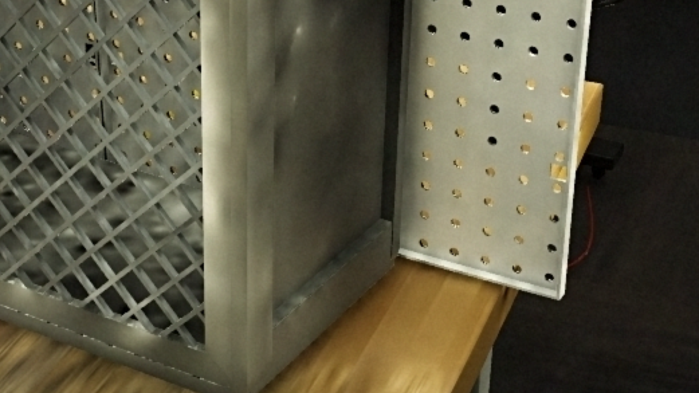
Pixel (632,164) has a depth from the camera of 2.98 m.
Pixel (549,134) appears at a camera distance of 1.10 m.
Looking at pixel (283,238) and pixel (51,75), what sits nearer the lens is pixel (283,238).
